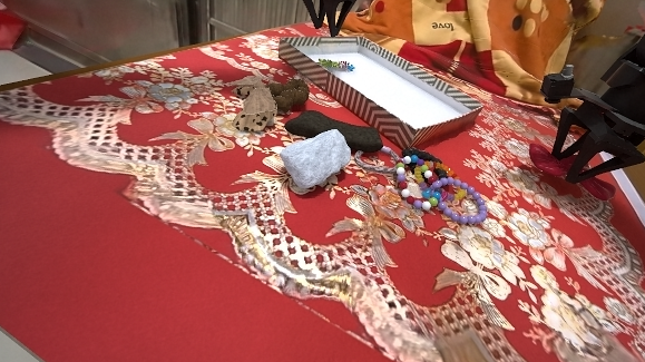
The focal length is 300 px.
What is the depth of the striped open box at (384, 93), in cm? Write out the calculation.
Real size ≈ 36.5 cm
Endpoints: (282, 36), (451, 131)
Size in the image = √((451 − 282)² + (131 − 36)²) = 194 px
Distance from the camera = focal length × real size ÷ size in the image = 300 × 36.5 ÷ 194 = 56.4 cm
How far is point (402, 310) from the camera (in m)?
0.238
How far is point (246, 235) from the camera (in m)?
0.256
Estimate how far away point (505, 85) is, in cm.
74.5
